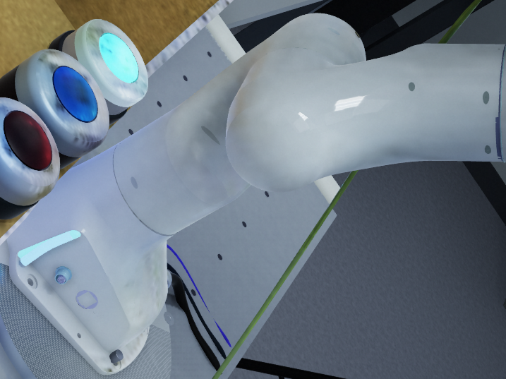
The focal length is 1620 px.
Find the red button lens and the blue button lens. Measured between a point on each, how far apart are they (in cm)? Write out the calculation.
Red button lens: pixel (20, 142), depth: about 96.3 cm
Blue button lens: pixel (77, 104), depth: about 102.8 cm
Gap in the image plane: about 4.0 cm
Depth gap = 102.8 - 96.3 = 6.5 cm
Straight-line distance = sqrt(gap in the image plane^2 + depth gap^2) = sqrt(4.0^2 + 6.5^2) = 7.6 cm
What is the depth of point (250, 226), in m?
2.089
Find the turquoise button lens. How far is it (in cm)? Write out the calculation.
Position in the image: (123, 63)
Edge pixels: (103, 35), (134, 80)
Size in the image = sqrt((134 - 103)^2 + (80 - 35)^2) = 55 px
Actual size: about 3.7 cm
Distance from the camera = focal length * actual size / size in the image = 1620 * 3.7 / 55 = 109.0 cm
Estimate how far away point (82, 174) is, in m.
1.644
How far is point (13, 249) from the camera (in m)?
1.656
